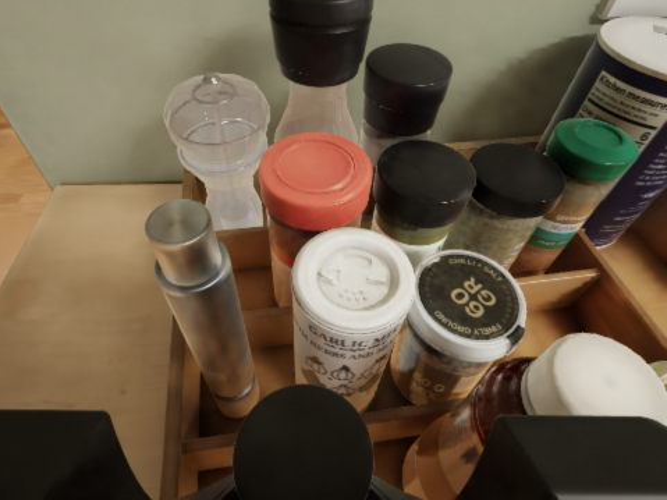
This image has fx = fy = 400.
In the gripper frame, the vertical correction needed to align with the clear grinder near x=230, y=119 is 4.5 inches up.
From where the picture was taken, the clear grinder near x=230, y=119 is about 8.7 inches away.
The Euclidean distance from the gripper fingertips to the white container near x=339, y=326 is 2.1 inches.
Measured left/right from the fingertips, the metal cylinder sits 1.3 inches to the left.
